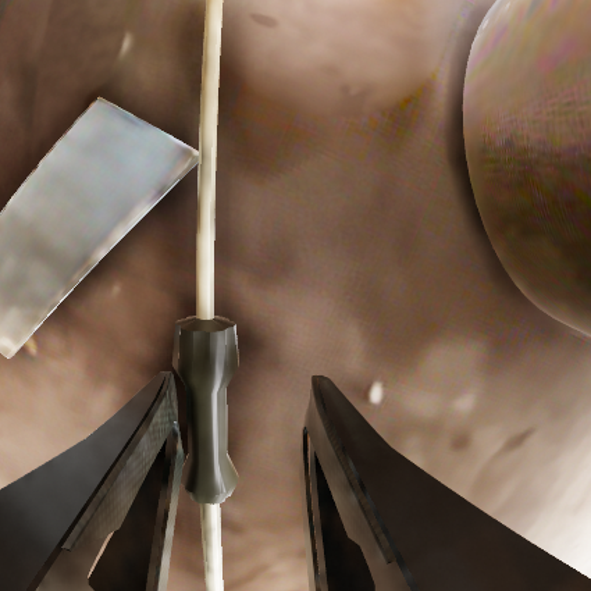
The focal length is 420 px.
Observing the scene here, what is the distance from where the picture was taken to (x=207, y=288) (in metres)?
0.093

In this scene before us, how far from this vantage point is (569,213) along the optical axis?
66 mm

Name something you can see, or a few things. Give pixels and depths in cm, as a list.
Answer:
- pale grey rectangular slab (98,193): 9.0 cm

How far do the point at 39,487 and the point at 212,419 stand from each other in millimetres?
52

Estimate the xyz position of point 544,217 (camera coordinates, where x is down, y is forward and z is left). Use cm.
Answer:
(-1.4, 7.4, -5.0)

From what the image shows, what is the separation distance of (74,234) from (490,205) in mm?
101

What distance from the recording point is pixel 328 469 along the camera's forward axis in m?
0.069

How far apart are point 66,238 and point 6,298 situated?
25 mm

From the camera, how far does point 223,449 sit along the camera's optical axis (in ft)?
0.334

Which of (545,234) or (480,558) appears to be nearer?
(480,558)

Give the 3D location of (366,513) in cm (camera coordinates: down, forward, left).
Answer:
(2.8, 4.9, -0.9)

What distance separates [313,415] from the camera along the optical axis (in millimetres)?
86

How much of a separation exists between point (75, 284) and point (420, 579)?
3.73 inches

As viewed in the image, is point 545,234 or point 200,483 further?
point 200,483

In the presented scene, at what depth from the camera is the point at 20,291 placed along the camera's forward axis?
0.305ft

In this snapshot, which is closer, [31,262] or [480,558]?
[480,558]

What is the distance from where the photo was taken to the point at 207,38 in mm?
80

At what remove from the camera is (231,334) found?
0.095 metres
